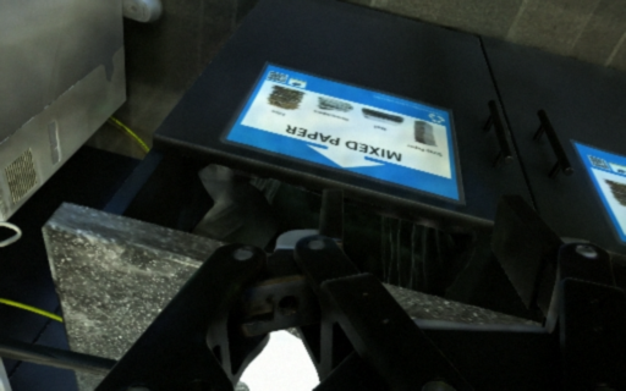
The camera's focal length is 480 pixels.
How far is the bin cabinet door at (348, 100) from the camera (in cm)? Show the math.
Actual span ≈ 43.0 cm
Endpoints: (208, 64), (512, 143)
Apparent span = √((512 - 208)² + (143 - 64)²) = 314 px
Depth = focal length × actual span / apparent span = 480 × 43.0 / 314 = 65.7 cm
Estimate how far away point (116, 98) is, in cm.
122.0
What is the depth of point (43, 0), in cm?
83.5
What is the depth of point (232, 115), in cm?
60.5
